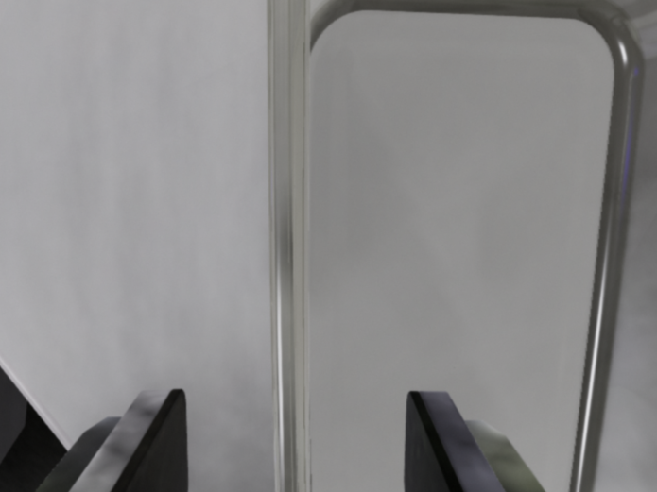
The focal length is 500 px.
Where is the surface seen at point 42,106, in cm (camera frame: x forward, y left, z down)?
(10.1, 5.9, -2.9)

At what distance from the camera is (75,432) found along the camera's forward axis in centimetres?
11.6

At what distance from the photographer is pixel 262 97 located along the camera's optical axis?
110 mm

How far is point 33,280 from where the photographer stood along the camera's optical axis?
0.351 feet

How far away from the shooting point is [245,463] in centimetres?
12.8

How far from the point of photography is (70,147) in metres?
0.103

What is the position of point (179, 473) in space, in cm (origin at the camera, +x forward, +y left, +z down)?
(7.9, 2.4, 3.6)

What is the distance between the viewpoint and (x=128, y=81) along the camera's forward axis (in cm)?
10.3

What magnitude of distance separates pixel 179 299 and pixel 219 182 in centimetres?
2.9

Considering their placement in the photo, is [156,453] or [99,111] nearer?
[156,453]

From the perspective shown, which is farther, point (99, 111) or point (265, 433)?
point (265, 433)

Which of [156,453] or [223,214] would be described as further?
[223,214]

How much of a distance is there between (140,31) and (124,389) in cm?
8.0

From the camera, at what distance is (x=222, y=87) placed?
10.8cm

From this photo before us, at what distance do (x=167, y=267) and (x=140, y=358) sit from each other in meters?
0.023

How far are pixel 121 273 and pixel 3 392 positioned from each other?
0.813 meters

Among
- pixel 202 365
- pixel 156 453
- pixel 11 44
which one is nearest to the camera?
pixel 156 453

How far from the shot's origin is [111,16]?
0.100 metres

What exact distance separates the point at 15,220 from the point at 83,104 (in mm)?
29

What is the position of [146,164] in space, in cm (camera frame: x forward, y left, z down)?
(10.8, 4.0, -1.8)

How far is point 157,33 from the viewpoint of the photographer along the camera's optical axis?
0.337 ft

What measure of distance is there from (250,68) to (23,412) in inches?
38.72

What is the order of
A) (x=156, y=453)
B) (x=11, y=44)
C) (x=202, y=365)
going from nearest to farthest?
(x=156, y=453), (x=11, y=44), (x=202, y=365)
